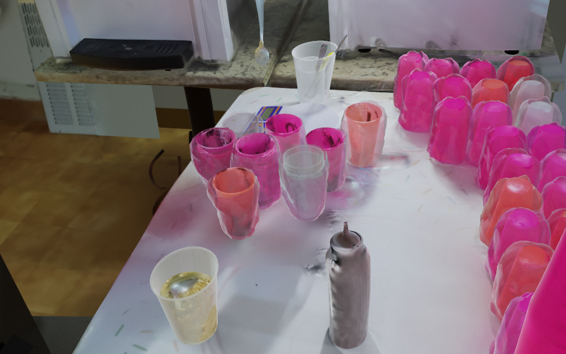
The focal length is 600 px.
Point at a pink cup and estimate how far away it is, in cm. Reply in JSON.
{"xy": [223, 142], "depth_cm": 116.4}
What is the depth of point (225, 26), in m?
1.522
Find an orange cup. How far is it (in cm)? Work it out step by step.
Position in the image: (236, 207)
Edge pixels: (225, 169), (253, 234)
Span in pixels = √((253 − 225)² + (234 − 169)²) = 71 px
True span ≈ 12.9 cm
Distance = focal length × true span ÷ span in pixels = 600 × 12.9 ÷ 71 = 109.0 cm
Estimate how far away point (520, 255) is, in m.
0.843
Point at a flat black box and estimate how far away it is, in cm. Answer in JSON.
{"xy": [131, 63], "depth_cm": 153.9}
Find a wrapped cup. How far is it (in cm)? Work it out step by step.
Position in the image: (417, 110)
Edge pixels: (414, 132), (420, 69)
Span in pixels = √((420 − 414)² + (132 − 69)²) = 63 px
True span ≈ 13.7 cm
Distance = focal length × true span ÷ span in pixels = 600 × 13.7 ÷ 63 = 130.5 cm
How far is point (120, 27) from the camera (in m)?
1.603
